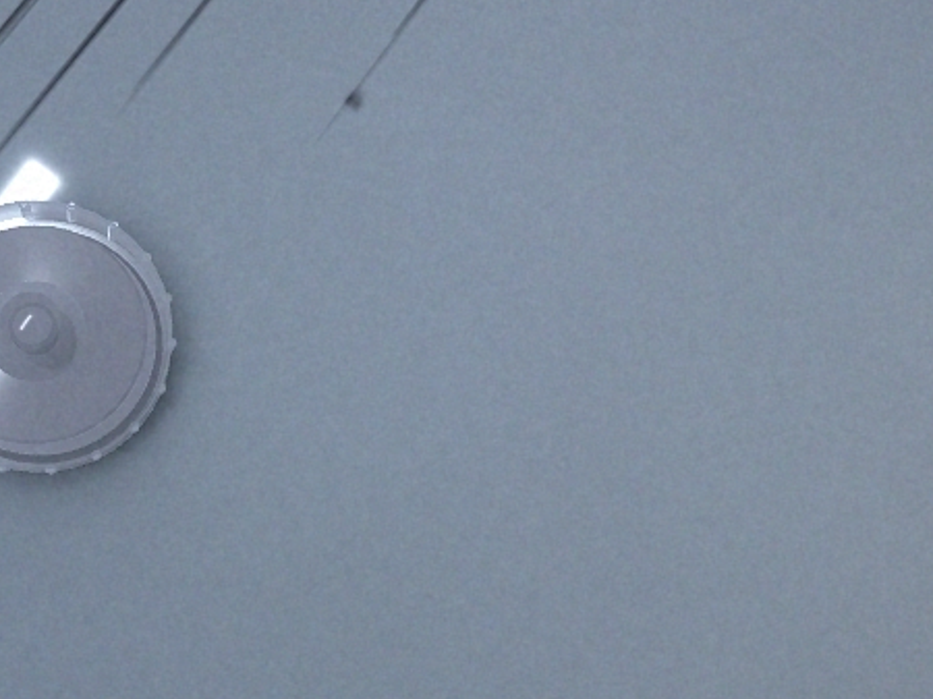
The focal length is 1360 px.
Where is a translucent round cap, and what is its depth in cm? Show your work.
Position in the image: (83, 314)
Edges: (21, 199), (46, 472)
Size in the image = √((46 − 21)² + (472 − 199)²) = 274 px
Physical size ≈ 3.0 cm
Distance from the camera = focal length × physical size / size in the image = 1360 × 3.0 / 274 = 14.9 cm
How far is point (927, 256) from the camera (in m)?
0.188
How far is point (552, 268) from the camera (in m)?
0.177
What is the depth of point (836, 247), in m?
0.185
